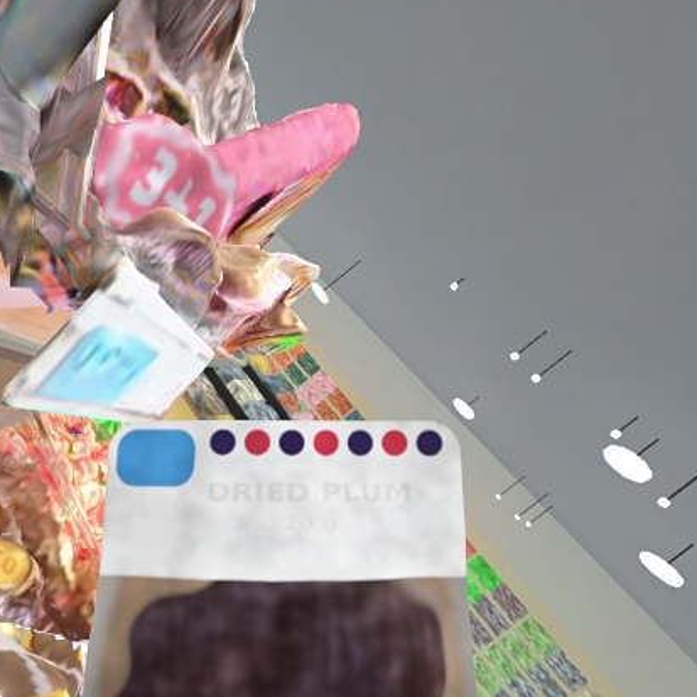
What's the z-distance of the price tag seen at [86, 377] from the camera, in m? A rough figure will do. about 0.11m
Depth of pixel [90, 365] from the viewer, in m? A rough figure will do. about 0.11m
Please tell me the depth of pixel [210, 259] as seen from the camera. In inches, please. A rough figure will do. about 5in
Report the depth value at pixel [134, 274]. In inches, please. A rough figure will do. about 4in
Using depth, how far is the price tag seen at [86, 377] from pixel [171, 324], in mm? about 33mm
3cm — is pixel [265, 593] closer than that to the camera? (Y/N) N
